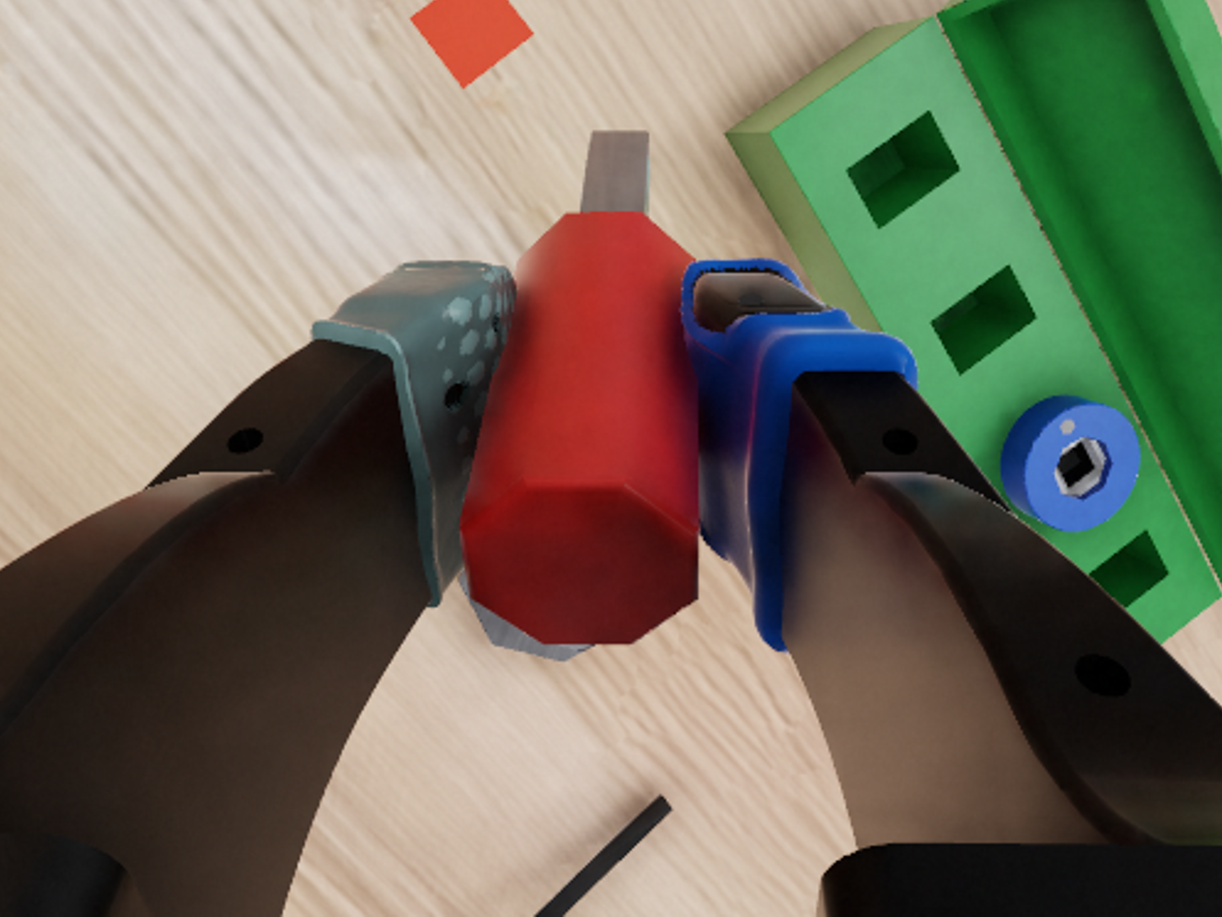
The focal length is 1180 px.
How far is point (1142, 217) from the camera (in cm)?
28.1
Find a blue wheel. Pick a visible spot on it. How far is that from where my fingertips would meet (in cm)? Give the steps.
Where the fingertips would meet: at (605, 314), depth ≈ 12.7 cm
Blue wheel: at (1080, 468), depth ≈ 29.3 cm
Ahead = object depth − fingertip depth = 29.3 − 12.7 = 16.6 cm
Right of the fingertips ≈ 11.2 cm
Down from the fingertips ≈ 2.3 cm
Total distance = √(ahead² + right² + down²) = √(16.6² + 11.2² + 2.3²) = 20.2 cm
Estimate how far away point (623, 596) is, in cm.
9.6
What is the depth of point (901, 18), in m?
0.29
